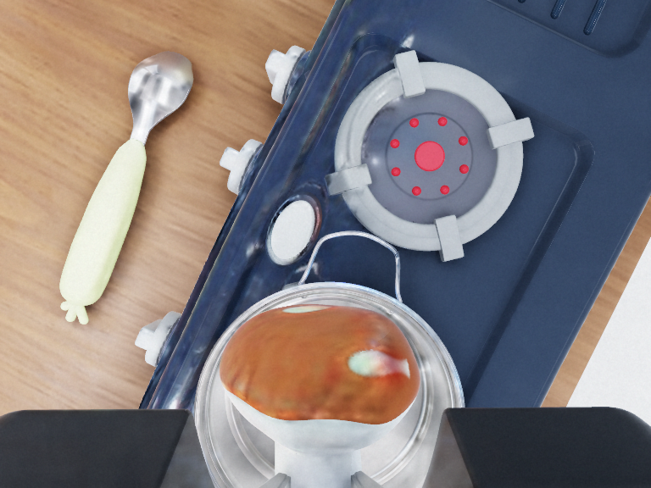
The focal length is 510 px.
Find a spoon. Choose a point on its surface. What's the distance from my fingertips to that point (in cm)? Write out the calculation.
Where the fingertips would meet: pixel (318, 480), depth ≈ 15.1 cm
Spoon: pixel (96, 254), depth ≈ 24.9 cm
Ahead = object depth - fingertip depth = 24.9 - 15.1 = 9.8 cm
Right of the fingertips ≈ -11.1 cm
Down from the fingertips ≈ -6.5 cm
Straight-line distance = √(ahead² + right² + down²) = √(9.8² + (-11.1)² + (-6.5)²) = 16.2 cm
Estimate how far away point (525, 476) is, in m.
0.04
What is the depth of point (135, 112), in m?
0.25
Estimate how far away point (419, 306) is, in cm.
22.4
